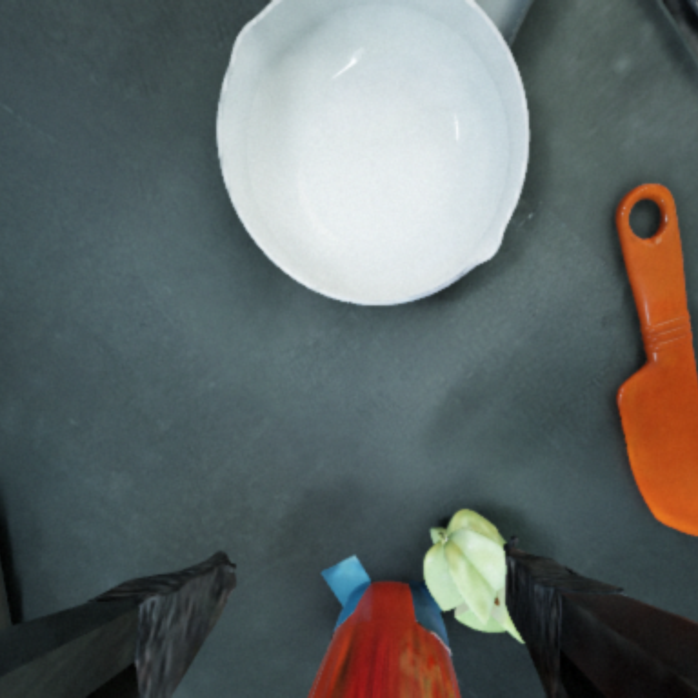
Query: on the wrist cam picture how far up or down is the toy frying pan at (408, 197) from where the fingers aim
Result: 4.9 inches up
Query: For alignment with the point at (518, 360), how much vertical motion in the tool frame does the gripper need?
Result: 1.9 inches up
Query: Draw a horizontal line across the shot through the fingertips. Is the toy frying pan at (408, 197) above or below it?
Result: above
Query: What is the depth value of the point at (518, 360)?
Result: 6.9 inches
